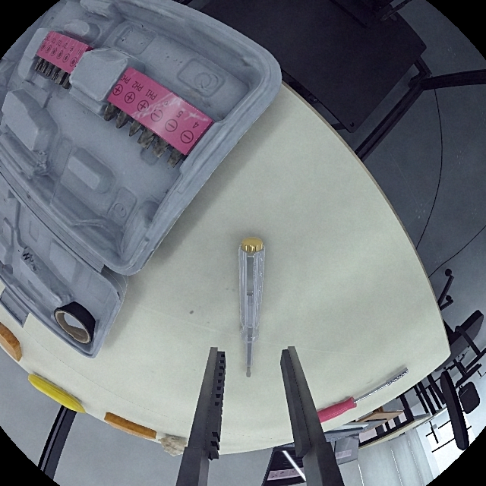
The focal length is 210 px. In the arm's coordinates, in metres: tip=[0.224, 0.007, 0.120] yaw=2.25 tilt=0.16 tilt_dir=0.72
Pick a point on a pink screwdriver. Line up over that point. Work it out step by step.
Pink screwdriver: at (323, 412)
Spot straight below the gripper: (251, 322)
Offset right in the image ≈ 0.112 m
Offset up in the image ≈ -0.221 m
Image right, in the arm's axes = (cos(yaw), sin(yaw)) = (cos(2.25), sin(2.25)) = (-0.628, 0.778)
Image up, in the arm's axes = (-sin(yaw), cos(yaw)) = (-0.778, -0.628)
Move = offset right * image right + offset up * image up = 0.112 * (-0.628, 0.778) + (-0.221) * (-0.778, -0.628) = (0.102, 0.226) m
Goal = tip + move = (0.224, 0.007) + (0.102, 0.226) = (0.326, 0.233) m
Distance to move = sqrt(0.102^2 + 0.226^2) = 0.248 m
Lined up to begin with (within 0.02 m)? 0.248 >= 0.02, so no
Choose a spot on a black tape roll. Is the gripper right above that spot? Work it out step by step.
Black tape roll: at (89, 323)
Spot straight below the gripper: (251, 322)
Offset right in the image ≈ -0.128 m
Offset up in the image ≈ -0.018 m
Image right, in the arm's axes = (cos(yaw), sin(yaw)) = (cos(2.25), sin(2.25)) = (-0.628, 0.778)
Image up, in the arm's axes = (-sin(yaw), cos(yaw)) = (-0.778, -0.628)
Move = offset right * image right + offset up * image up = -0.128 * (-0.628, 0.778) + (-0.018) * (-0.778, -0.628) = (0.094, -0.088) m
Goal = tip + move = (0.224, 0.007) + (0.094, -0.088) = (0.318, -0.081) m
Distance to move = sqrt(0.094^2 + (-0.088)^2) = 0.129 m
Lined up (within 0.02 m)? 0.129 >= 0.02, so no
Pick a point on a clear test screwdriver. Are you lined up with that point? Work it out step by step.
Clear test screwdriver: at (248, 282)
Spot straight below the gripper: (251, 322)
Offset right in the image ≈ -0.001 m
Offset up in the image ≈ 0.032 m
Image right, in the arm's axes = (cos(yaw), sin(yaw)) = (cos(2.25), sin(2.25)) = (-0.628, 0.778)
Image up, in the arm's axes = (-sin(yaw), cos(yaw)) = (-0.778, -0.628)
Move = offset right * image right + offset up * image up = -0.001 * (-0.628, 0.778) + 0.032 * (-0.778, -0.628) = (-0.024, -0.021) m
Goal = tip + move = (0.224, 0.007) + (-0.024, -0.021) = (0.200, -0.014) m
Distance to move = sqrt((-0.024)^2 + (-0.021)^2) = 0.032 m
Lined up (within 0.02 m)? 0.032 >= 0.02, so no
